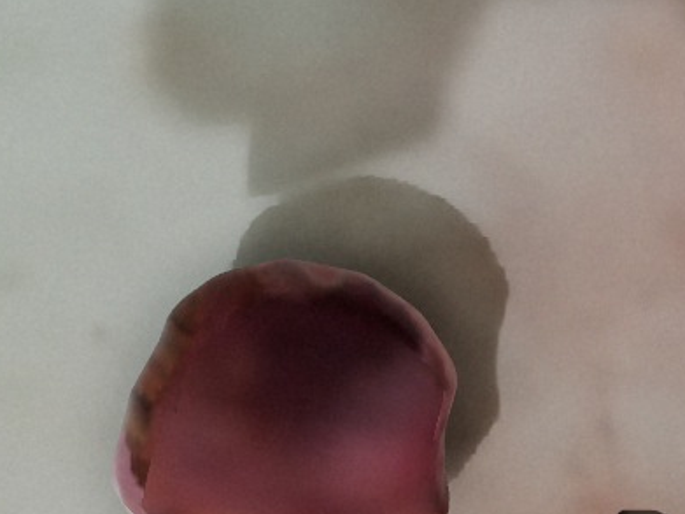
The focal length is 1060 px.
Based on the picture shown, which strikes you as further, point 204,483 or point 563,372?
point 563,372

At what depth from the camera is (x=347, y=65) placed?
0.177 meters

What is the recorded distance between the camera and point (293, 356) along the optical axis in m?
0.154

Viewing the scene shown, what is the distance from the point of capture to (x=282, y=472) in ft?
0.511

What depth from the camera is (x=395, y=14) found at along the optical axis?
0.177 meters

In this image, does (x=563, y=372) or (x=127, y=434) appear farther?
(x=563, y=372)

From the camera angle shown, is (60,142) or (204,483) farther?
(60,142)

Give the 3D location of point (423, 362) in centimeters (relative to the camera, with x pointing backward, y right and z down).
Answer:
(-15.7, 1.2, 1.6)

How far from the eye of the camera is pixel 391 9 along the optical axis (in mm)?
176

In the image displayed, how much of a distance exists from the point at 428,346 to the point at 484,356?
2.6 centimetres

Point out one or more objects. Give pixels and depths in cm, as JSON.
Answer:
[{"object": "small red meat scrap", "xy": [272, 442], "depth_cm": 15.5}]

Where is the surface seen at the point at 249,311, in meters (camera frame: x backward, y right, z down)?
(-0.152, -0.013, 0.008)

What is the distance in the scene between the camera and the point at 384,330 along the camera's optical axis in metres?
0.156

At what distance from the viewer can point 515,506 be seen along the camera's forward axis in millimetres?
185

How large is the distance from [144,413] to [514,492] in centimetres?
6.8

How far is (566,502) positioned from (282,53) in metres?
0.091

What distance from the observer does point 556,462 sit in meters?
0.184

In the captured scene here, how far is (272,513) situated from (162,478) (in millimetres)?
17
